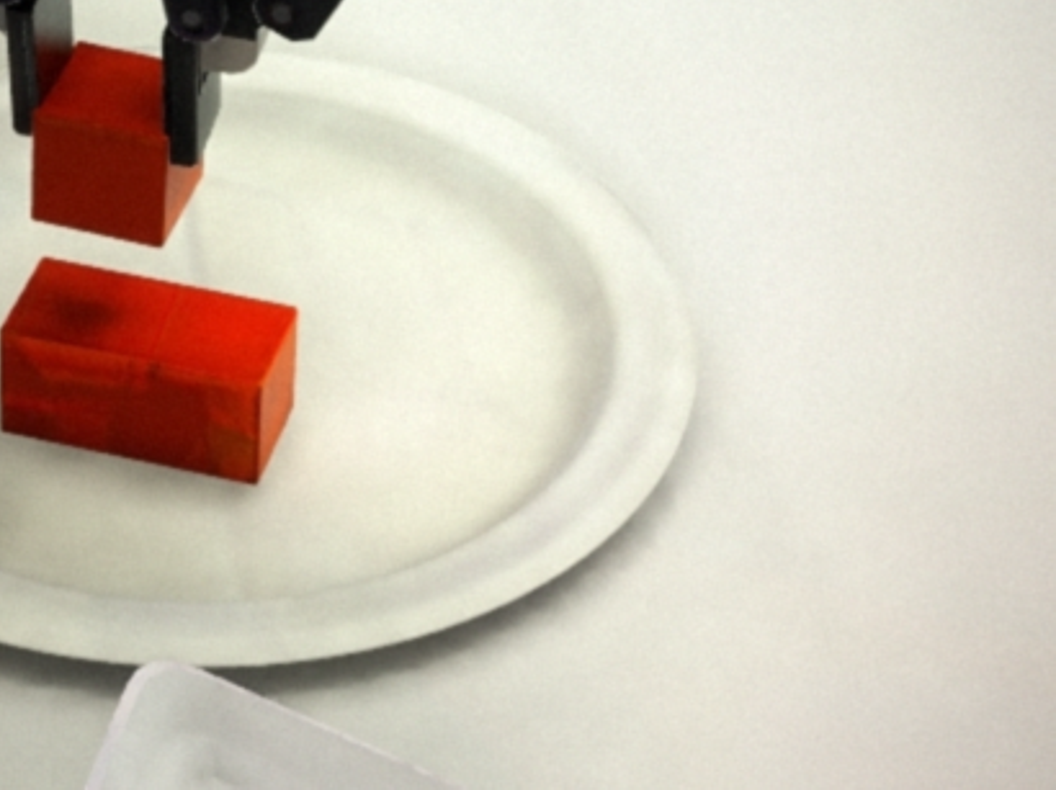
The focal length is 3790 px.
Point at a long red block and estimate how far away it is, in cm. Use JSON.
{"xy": [179, 369], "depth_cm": 79.7}
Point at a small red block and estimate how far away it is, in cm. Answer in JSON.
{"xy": [124, 153], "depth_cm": 76.7}
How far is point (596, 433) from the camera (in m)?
0.808
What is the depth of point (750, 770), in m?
0.745
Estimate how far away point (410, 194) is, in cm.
89.8
